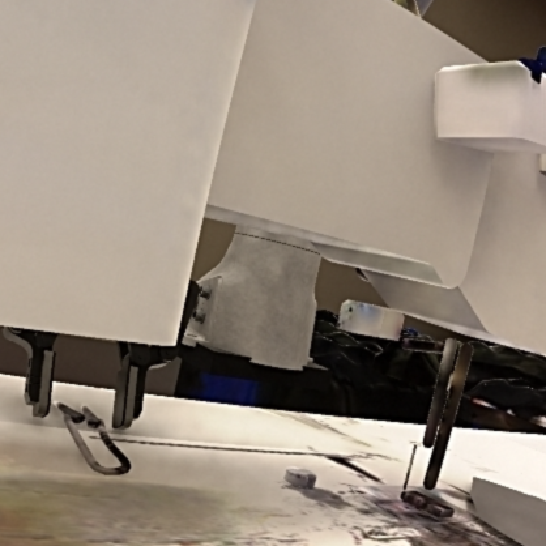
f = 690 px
> How much distance separates the camera from point (384, 281)?
39.4 cm.
> How much distance separates the camera from point (195, 141)?
18.7 cm.
> How much distance separates the camera from point (30, 443)?
35.1 cm.
